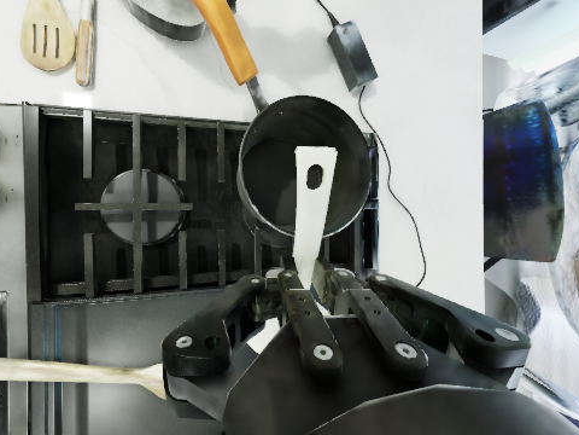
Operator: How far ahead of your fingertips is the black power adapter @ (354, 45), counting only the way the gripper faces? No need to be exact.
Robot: about 32 centimeters
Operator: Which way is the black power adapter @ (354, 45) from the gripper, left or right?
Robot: right
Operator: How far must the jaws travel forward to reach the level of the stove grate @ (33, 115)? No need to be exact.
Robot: about 17 centimeters
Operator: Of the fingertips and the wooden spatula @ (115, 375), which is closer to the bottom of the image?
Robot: the wooden spatula @ (115, 375)
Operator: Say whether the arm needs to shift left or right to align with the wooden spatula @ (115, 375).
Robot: left
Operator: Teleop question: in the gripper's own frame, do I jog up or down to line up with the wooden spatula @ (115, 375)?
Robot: down
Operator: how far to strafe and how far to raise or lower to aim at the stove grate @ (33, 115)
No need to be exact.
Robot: left 31 centimeters; up 13 centimeters
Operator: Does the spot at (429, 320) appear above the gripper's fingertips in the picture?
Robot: no
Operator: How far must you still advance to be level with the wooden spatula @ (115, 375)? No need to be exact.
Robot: about 11 centimeters
